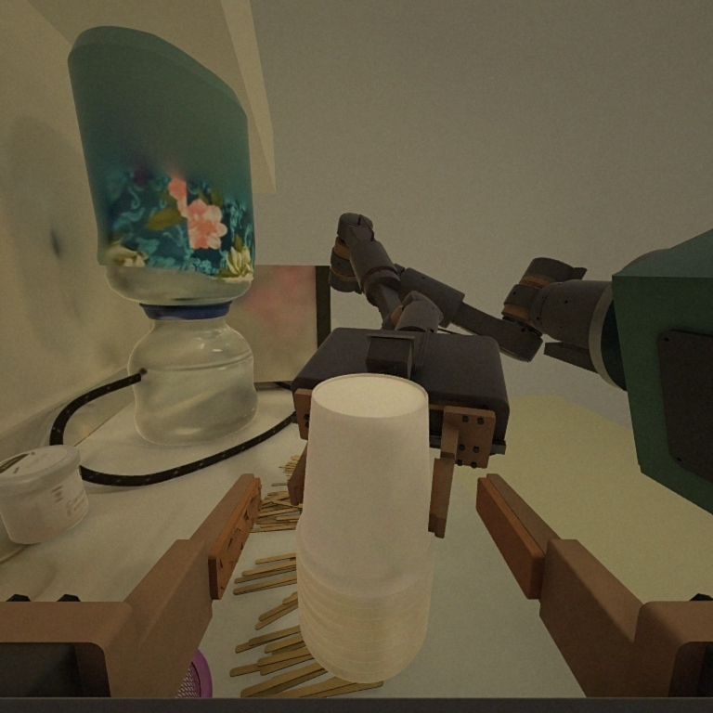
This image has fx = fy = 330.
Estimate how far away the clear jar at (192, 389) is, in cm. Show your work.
True span: about 26.3 cm
Endpoints: (183, 304), (199, 443)
Span in pixels = sqrt((199 - 183)^2 + (443 - 304)^2) = 140 px
Depth = focal length * true span / span in pixels = 330 * 26.3 / 140 = 62.0 cm
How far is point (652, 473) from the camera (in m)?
0.36
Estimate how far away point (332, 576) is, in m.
0.13
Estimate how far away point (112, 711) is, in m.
0.03
